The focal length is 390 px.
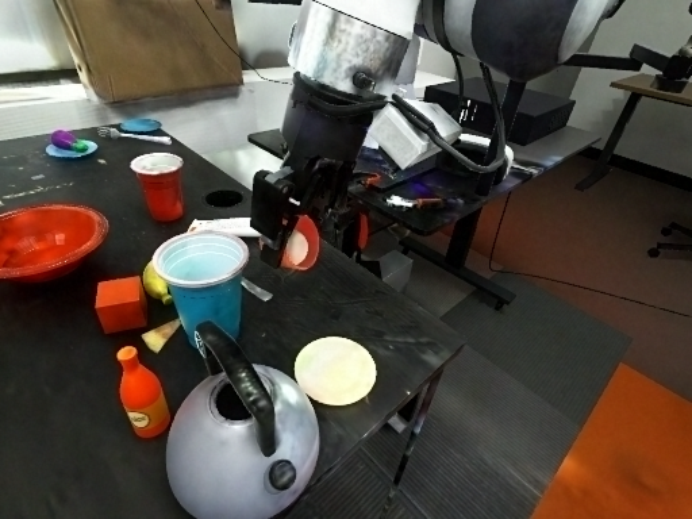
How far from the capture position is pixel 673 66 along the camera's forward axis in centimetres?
41.4

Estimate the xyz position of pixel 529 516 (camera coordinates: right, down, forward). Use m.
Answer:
(0.495, 0.696, 1.046)

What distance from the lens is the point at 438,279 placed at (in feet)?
6.061

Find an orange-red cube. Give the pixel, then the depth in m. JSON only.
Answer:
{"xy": [131, 310], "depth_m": 0.469}

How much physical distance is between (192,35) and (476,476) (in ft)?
5.454

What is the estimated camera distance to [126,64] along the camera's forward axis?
120.0 centimetres

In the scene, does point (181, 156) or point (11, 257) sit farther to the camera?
point (181, 156)

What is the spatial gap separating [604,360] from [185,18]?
1975 mm

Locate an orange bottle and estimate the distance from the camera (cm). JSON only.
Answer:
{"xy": [143, 410], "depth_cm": 35.1}

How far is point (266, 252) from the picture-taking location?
38.1 centimetres

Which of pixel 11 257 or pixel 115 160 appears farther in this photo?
pixel 115 160

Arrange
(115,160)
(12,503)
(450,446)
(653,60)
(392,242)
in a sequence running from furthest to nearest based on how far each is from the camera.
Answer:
(392,242) > (450,446) > (115,160) > (653,60) > (12,503)

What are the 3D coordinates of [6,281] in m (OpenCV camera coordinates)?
(-0.467, 0.031, 0.532)

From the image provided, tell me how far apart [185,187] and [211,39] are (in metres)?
0.858

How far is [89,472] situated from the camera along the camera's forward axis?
35.0cm

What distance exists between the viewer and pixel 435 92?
1277 mm

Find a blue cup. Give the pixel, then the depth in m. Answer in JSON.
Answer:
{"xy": [204, 258], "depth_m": 0.471}

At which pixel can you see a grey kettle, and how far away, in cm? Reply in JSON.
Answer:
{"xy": [223, 437], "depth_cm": 29.8}

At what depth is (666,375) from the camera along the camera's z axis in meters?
1.498

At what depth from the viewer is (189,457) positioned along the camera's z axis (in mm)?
301

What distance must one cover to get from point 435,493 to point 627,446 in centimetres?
67.3

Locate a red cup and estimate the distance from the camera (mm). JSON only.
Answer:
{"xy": [165, 177], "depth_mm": 631}

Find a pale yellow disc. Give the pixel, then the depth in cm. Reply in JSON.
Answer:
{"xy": [345, 360], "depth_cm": 47.4}
